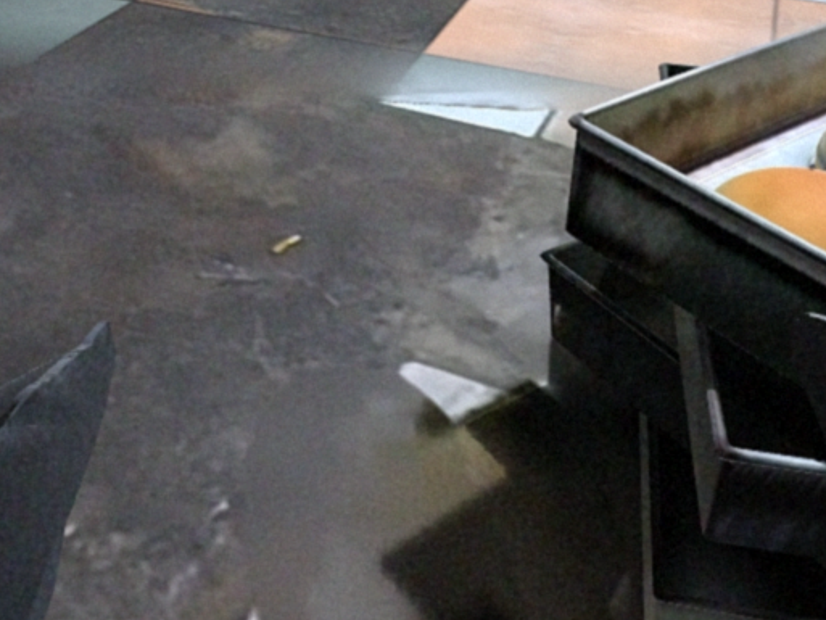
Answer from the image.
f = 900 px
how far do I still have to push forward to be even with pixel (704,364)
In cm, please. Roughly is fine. Pixel (704,364) is 25cm ahead.
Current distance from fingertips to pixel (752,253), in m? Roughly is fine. The fingertips are 0.30m from pixel (752,253).
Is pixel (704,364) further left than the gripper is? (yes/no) no
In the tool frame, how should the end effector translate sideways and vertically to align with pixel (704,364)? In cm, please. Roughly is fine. The gripper should go 15cm right and 13cm down.
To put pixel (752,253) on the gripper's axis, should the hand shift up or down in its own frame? It's down.
